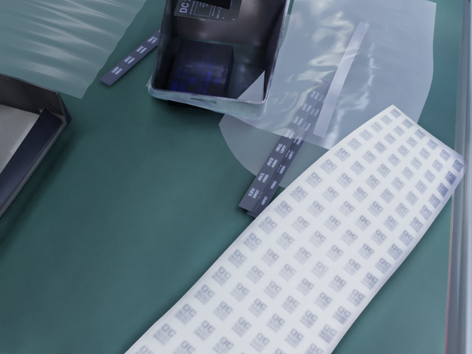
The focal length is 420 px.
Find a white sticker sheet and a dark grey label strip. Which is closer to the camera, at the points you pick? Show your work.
White sticker sheet: at (311, 262), depth ≈ 33.6 cm
Dark grey label strip: at (282, 143), depth ≈ 39.8 cm
Comparison: 33.6 < 39.8
Answer: white sticker sheet
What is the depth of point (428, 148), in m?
0.402
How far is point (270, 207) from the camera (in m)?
0.337
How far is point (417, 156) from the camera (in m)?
0.389
